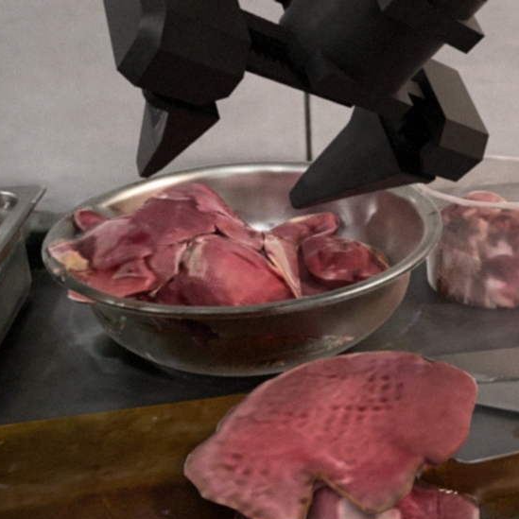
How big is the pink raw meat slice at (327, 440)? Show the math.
Real size ≈ 17.2 cm
Endpoints: (187, 477), (475, 403)
Apparent size = sqrt((475 - 187)^2 + (477 - 403)^2) = 297 px
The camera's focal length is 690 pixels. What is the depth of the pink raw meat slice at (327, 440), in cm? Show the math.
Distance from the camera = focal length * real size / apparent size = 690 * 17.2 / 297 = 40.0 cm
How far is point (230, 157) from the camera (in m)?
0.764
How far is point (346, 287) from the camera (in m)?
0.483
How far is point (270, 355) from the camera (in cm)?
50.6
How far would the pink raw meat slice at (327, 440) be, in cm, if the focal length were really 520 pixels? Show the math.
Distance from the camera = focal length * real size / apparent size = 520 * 17.2 / 297 = 30.1 cm
